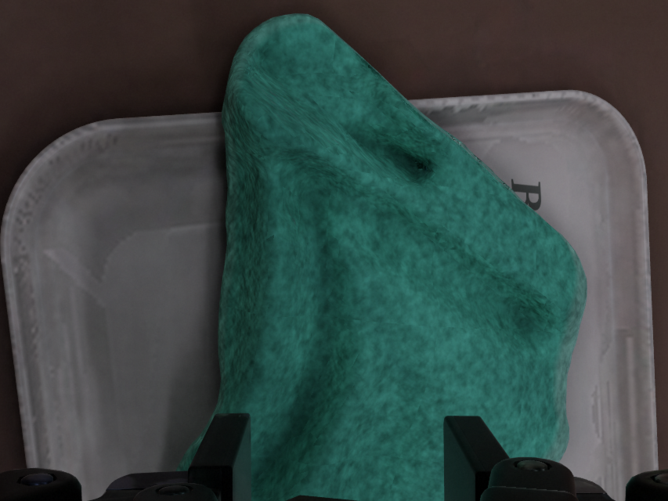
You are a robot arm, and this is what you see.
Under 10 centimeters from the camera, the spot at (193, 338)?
no
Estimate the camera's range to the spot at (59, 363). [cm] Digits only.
25.3
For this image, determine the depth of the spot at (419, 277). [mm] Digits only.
278
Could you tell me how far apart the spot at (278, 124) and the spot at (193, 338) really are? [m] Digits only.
0.074
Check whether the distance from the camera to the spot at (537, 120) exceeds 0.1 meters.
yes
